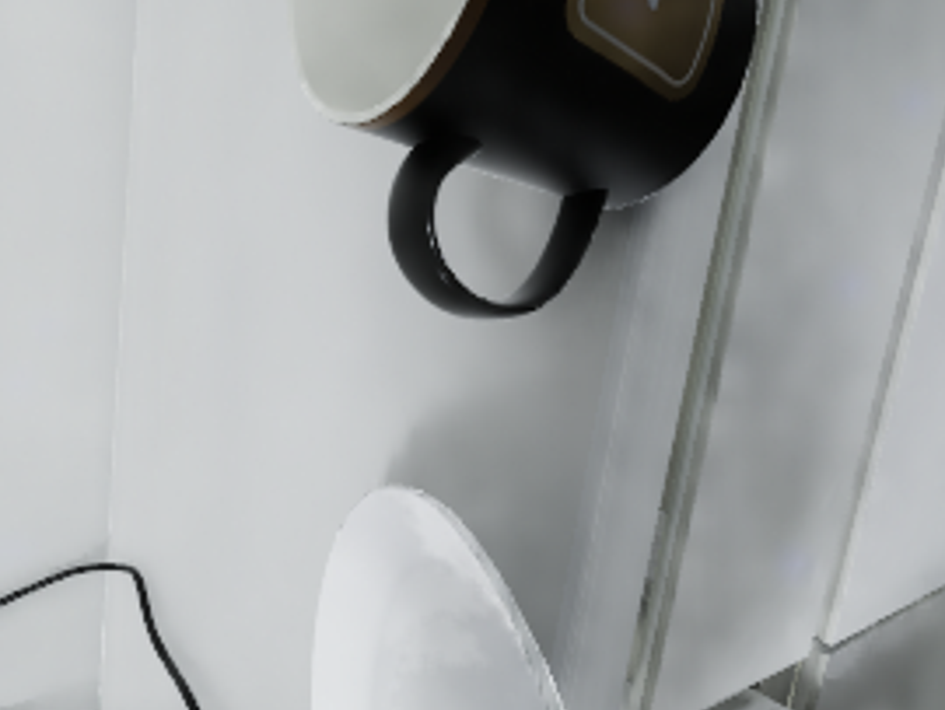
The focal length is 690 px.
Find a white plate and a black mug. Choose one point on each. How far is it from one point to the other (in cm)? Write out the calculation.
White plate: pixel (400, 634), depth ≈ 23.0 cm
Black mug: pixel (596, 22), depth ≈ 14.7 cm
Difference across the image ≈ 16.6 cm
Depth difference = 23.0 - 14.7 = 8.3 cm
Total distance = √(difference across the image² + depth difference²) = √(16.6² + 8.3²) = 18.6 cm
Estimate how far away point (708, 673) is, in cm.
32.0
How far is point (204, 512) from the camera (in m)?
0.476
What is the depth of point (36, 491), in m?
0.600
